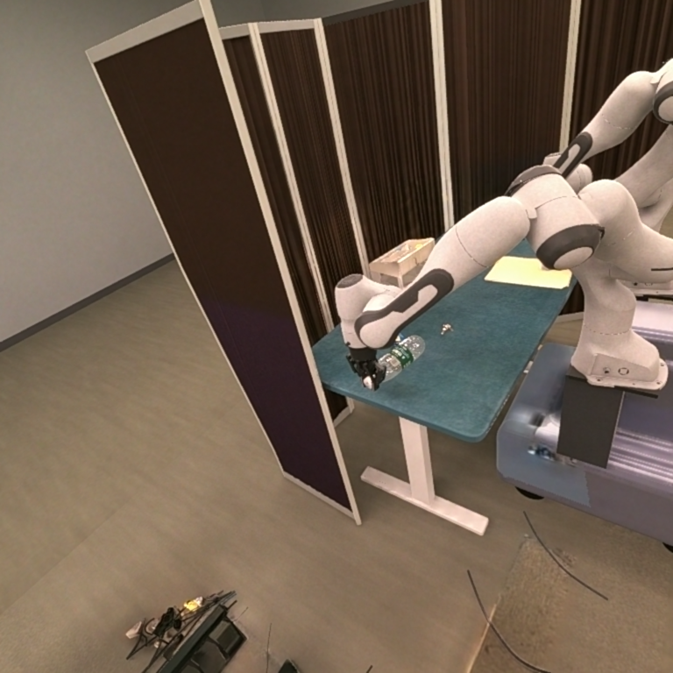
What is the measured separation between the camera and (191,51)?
92.1 cm

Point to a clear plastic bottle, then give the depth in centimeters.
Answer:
(405, 358), 123.5 centimeters

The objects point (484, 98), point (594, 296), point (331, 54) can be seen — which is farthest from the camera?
point (484, 98)

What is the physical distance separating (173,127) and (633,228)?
43.05 inches

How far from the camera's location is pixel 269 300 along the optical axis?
4.167ft

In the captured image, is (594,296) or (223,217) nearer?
(594,296)

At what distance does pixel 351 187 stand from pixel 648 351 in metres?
1.514

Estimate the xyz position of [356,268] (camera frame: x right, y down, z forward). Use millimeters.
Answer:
(106, -365, 2271)

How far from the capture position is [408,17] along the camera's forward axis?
1799 mm

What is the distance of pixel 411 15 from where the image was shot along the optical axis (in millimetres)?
1796

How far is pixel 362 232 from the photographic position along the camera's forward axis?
7.446ft

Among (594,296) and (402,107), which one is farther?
(402,107)

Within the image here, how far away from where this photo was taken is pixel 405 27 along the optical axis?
5.959 ft

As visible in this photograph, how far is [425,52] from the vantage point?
6.146 feet

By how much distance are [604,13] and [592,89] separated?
0.915 feet

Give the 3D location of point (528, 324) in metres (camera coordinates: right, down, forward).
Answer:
(0.647, -0.040, 1.422)

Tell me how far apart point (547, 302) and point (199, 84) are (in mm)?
1277

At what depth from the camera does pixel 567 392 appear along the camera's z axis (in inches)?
48.34
